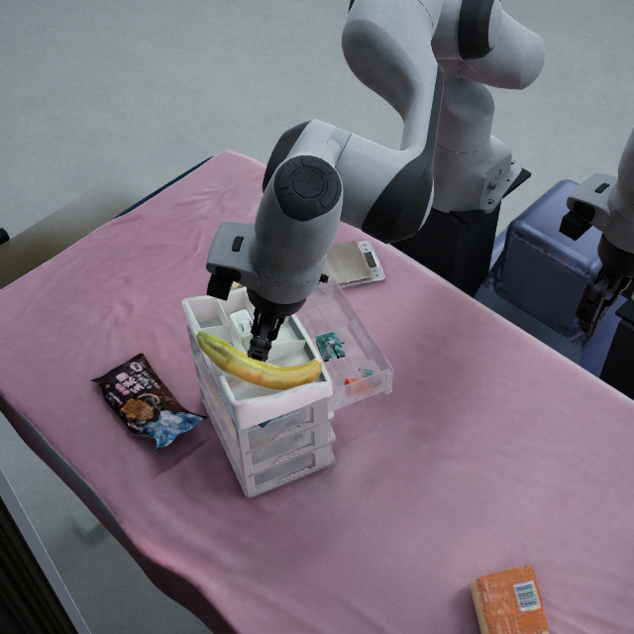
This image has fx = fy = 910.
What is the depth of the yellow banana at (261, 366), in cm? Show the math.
Physical span ≈ 16.0 cm
Endpoints: (205, 353), (315, 379)
Span in pixels = √((315 - 205)² + (379 - 353)²) = 113 px
Depth = focal length × physical span / span in pixels = 910 × 16.0 / 113 = 128.8 cm
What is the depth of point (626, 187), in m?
1.038
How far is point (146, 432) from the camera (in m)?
1.446
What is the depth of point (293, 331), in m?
1.362
